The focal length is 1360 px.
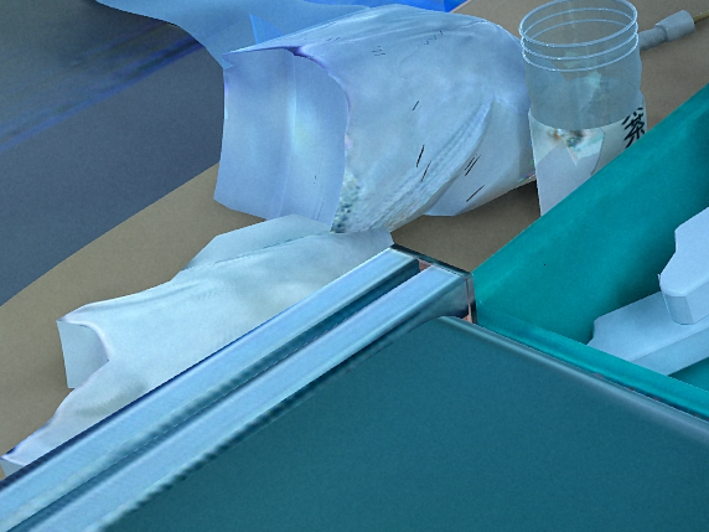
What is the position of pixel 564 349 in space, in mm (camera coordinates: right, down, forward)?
(79, 31, 513)

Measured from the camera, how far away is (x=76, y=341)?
0.676 meters

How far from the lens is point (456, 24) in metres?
0.689

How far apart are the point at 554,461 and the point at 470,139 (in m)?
0.325

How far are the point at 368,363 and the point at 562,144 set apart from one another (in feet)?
0.748

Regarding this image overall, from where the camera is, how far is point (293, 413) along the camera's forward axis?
44.7 cm

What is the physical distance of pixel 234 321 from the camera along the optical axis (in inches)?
25.50

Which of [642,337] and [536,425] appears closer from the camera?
[536,425]

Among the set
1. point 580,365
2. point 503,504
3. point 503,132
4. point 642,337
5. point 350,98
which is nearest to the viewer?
point 503,504

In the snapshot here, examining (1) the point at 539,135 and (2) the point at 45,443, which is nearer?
(2) the point at 45,443

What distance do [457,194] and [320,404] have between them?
1.018ft

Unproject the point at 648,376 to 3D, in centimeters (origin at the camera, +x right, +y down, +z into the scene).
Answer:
(10.6, 4.0, 49.1)

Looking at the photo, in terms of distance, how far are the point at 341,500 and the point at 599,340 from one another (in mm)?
228

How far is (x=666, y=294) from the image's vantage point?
536 mm

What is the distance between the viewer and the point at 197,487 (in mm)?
420

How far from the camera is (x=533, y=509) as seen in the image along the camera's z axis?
39.2cm

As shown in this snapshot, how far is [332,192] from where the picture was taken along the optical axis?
2.305 feet
